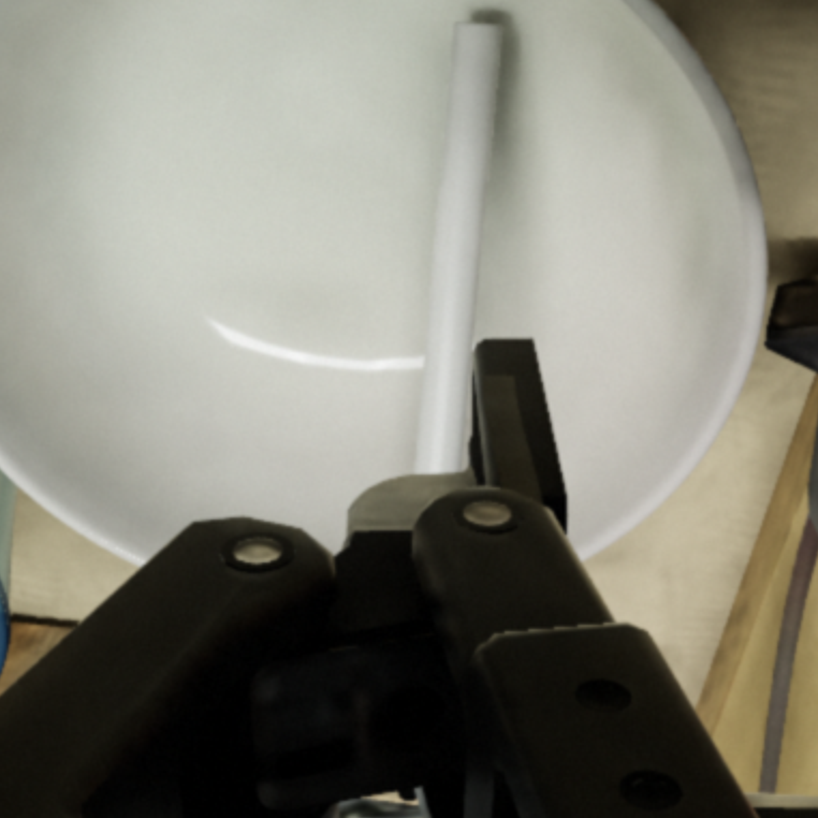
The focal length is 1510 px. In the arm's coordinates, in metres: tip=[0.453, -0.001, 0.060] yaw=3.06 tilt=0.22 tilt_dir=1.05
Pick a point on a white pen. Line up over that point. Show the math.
White pen: pixel (479, 65)
Spot straight below the gripper: (644, 67)
Gap right in the picture ≈ -0.026 m
Gap up in the picture ≈ -0.003 m
Picture right, in the arm's axes = (cos(yaw), sin(yaw)) = (cos(3.06), sin(3.06)) = (-0.997, 0.082)
Picture up, in the arm's axes = (-sin(yaw), cos(yaw)) = (-0.082, -0.997)
Move = gap right * picture right + gap up * picture up = -0.026 * (-0.997, 0.082) + (-0.003) * (-0.082, -0.997) = (0.026, 0.001) m
Target = tip + move = (0.453, -0.001) + (0.026, 0.001) = (0.479, 0.000) m
Distance to move = sqrt(0.026^2 + 0.001^2) = 0.026 m
Lined up to begin with (within 0.02 m)? 0.026 >= 0.02, so no
